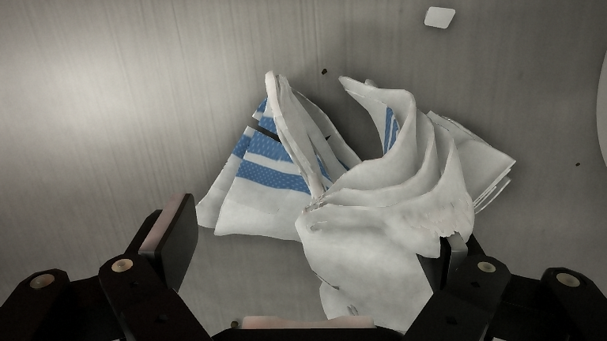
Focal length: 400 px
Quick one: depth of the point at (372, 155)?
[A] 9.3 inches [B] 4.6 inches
A
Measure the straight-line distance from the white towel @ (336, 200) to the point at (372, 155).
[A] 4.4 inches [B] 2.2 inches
A
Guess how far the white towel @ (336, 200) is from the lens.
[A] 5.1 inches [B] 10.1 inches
A
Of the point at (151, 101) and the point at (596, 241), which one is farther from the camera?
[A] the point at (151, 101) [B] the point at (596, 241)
B
